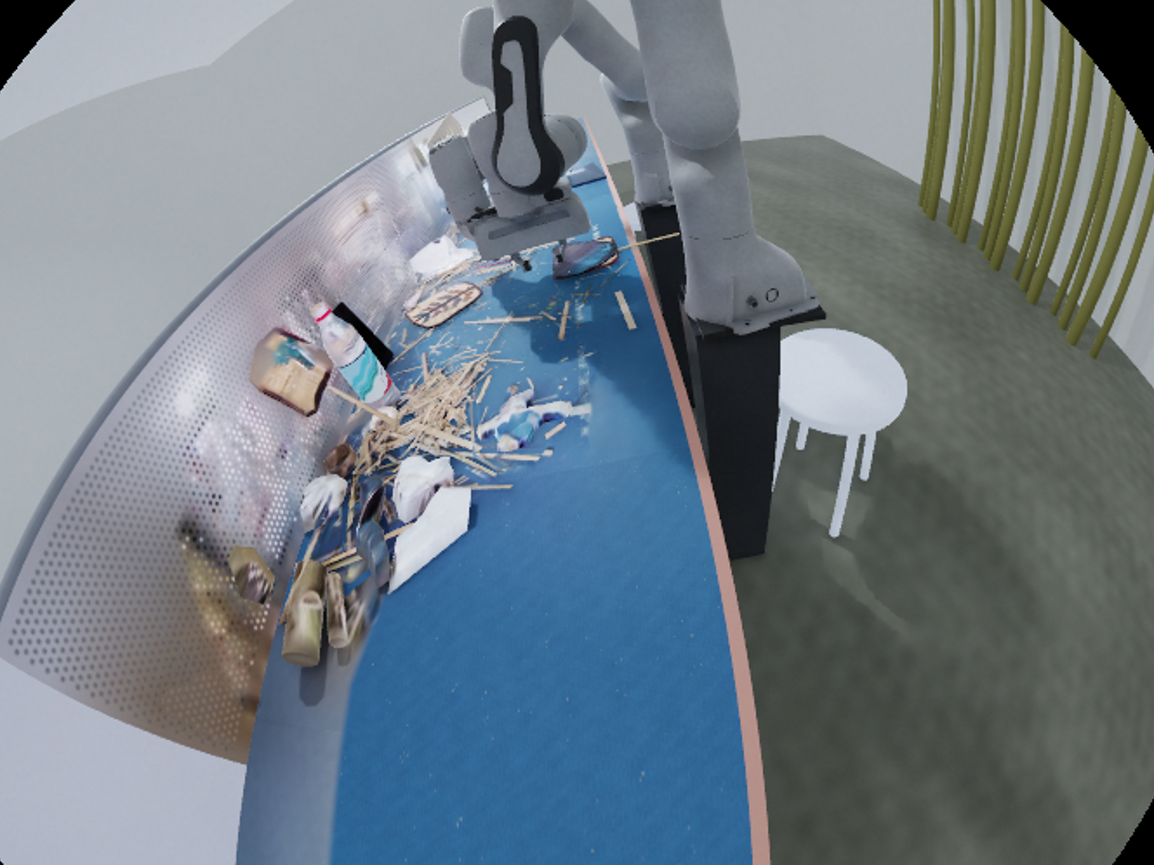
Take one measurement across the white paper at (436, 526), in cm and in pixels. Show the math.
Real size ≈ 15.5 cm
Endpoints: (389, 582), (470, 489)
Apparent size = √((470 - 389)² + (582 - 489)²) = 123 px
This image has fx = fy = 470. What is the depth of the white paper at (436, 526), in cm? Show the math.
Distance from the camera = focal length × real size / apparent size = 470 × 15.5 / 123 = 59.2 cm
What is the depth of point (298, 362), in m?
0.654
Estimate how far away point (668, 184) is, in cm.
100.0
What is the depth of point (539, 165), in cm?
51.0
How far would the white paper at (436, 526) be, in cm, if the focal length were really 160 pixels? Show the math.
Distance from the camera = focal length × real size / apparent size = 160 × 15.5 / 123 = 20.2 cm
